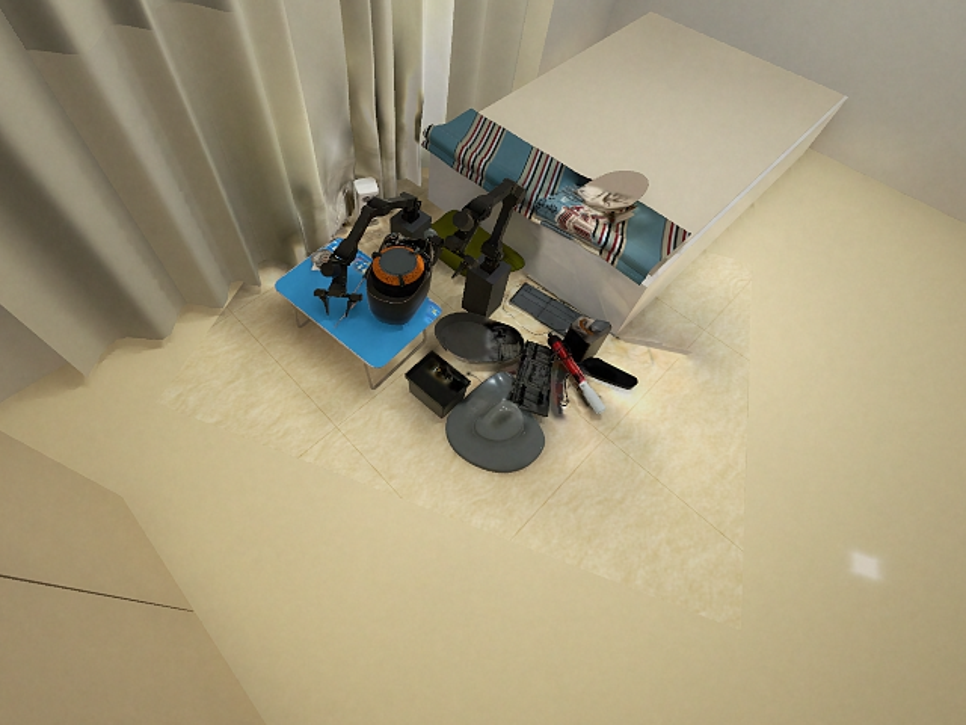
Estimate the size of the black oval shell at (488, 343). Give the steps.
Physical size ≈ 41.2 cm
Endpoints: (434, 326), (520, 354)
Size in the image = sqrt((520 - 434)^2 + (354 - 326)^2) = 90 px
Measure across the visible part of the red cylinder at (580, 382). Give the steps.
Physical size ≈ 42.1 cm
Endpoints: (548, 332), (600, 413)
Size in the image = sqrt((600 - 548)^2 + (413 - 332)^2) = 96 px
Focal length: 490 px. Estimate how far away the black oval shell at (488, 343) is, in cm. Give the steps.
Depth = focal length * physical size / size in the image = 490 * 41.2 / 90 = 224.3 cm
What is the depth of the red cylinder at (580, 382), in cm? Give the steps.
Depth = focal length * physical size / size in the image = 490 * 42.1 / 96 = 214.9 cm
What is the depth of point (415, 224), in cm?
226.5
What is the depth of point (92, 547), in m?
1.28
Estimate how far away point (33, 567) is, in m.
0.97
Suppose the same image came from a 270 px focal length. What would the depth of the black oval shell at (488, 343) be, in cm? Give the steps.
Depth = focal length * physical size / size in the image = 270 * 41.2 / 90 = 123.6 cm
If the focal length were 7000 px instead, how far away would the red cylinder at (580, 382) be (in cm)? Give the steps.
Depth = focal length * physical size / size in the image = 7000 * 42.1 / 96 = 3069.8 cm
